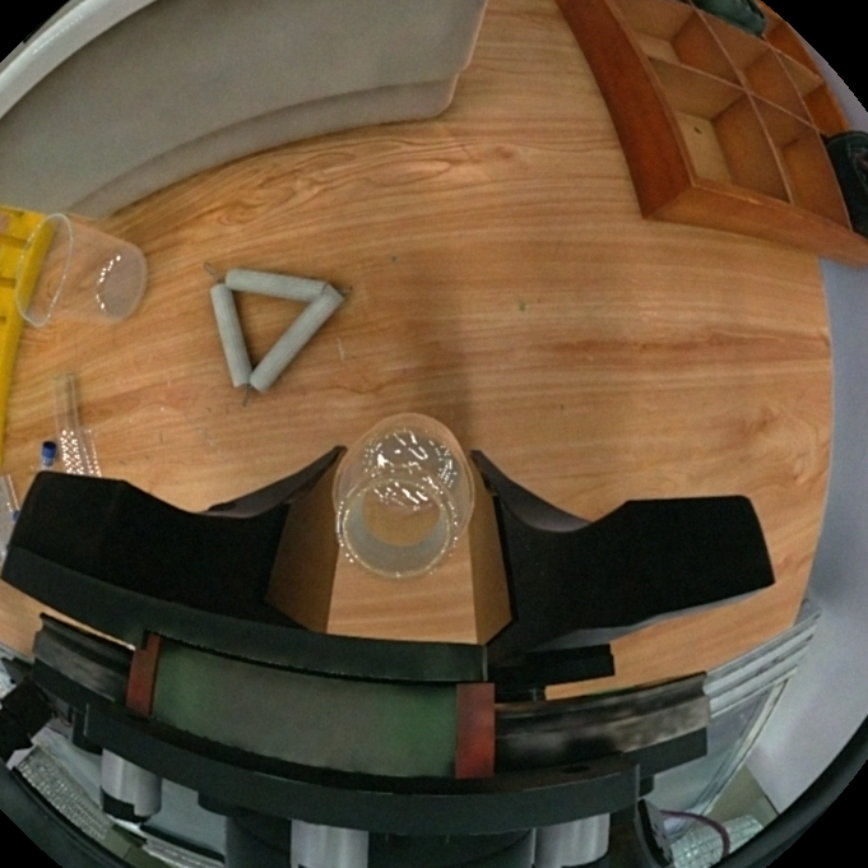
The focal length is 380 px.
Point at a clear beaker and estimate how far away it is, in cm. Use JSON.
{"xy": [379, 510], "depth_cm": 15.9}
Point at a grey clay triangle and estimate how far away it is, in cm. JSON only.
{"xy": [278, 286], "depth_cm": 16.8}
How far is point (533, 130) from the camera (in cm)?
15.9
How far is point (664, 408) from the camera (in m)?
0.180
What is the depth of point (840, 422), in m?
0.204
